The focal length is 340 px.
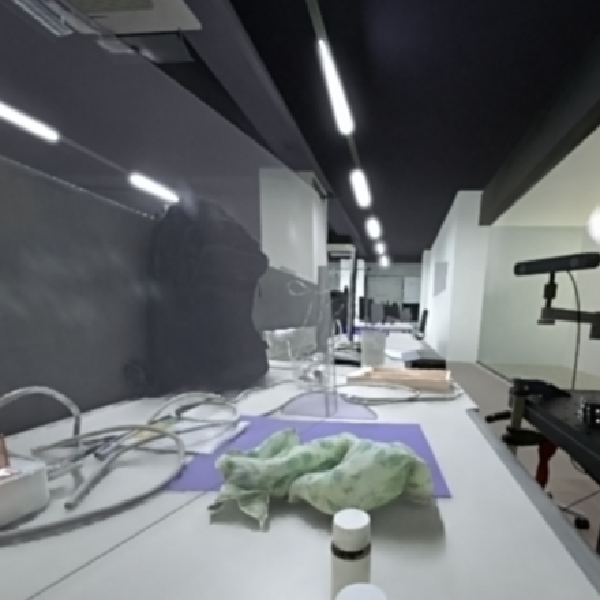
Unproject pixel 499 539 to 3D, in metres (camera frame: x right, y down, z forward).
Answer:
(0.178, 0.213, 0.222)

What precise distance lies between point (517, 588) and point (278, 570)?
0.584 feet

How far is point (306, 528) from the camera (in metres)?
0.268

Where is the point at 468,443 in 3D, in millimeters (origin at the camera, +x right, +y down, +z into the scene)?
(270, 233, 444)

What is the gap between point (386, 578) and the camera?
195mm

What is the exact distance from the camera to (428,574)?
0.635ft

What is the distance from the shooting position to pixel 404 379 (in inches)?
33.03

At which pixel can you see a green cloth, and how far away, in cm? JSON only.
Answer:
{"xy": [302, 473], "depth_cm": 31.3}

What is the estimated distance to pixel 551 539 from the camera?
214 mm

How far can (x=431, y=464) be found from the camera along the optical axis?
1.234 feet

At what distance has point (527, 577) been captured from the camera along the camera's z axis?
6.97 inches

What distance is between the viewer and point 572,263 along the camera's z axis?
1.915 ft
